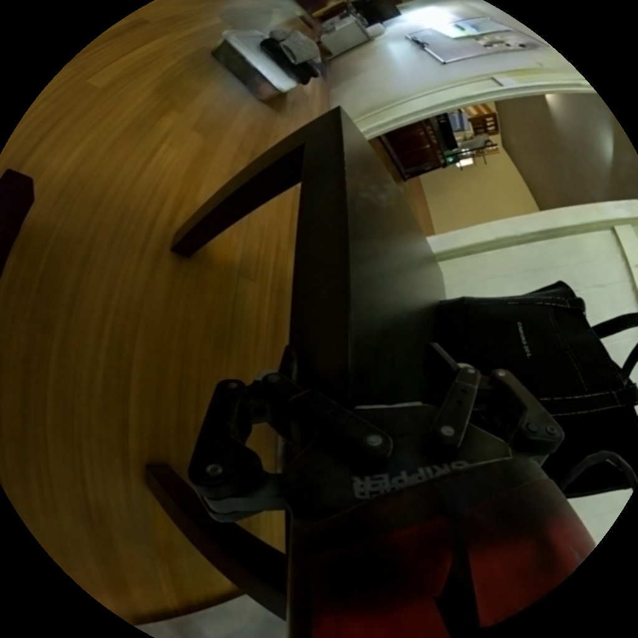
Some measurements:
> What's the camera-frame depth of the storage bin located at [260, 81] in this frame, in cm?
Its depth is about 66.3cm.
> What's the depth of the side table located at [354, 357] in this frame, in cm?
Its depth is about 14.4cm.
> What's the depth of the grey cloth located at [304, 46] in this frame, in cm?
Its depth is about 68.5cm.
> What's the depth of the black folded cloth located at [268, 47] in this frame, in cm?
Its depth is about 58.8cm.
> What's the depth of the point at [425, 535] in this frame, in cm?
Its depth is about 2.5cm.
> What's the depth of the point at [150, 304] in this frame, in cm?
Its depth is about 42.0cm.
